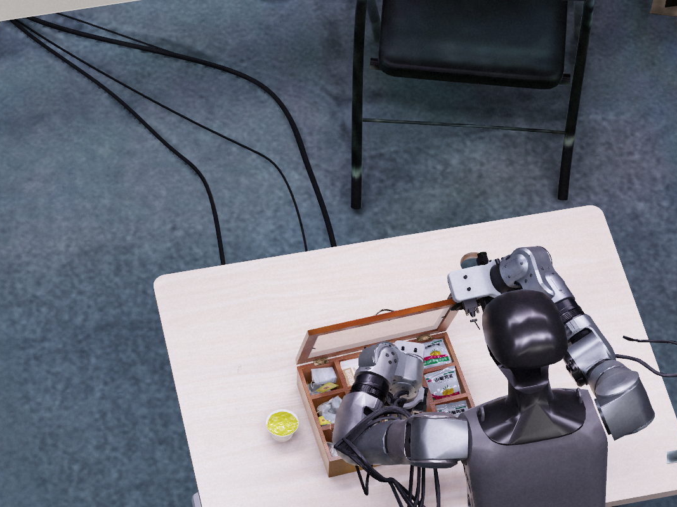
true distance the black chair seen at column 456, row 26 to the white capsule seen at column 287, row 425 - 1.15 metres.
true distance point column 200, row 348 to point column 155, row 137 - 1.16 metres.
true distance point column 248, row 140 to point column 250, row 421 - 1.27 metres.
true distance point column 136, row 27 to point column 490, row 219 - 0.89 metres.
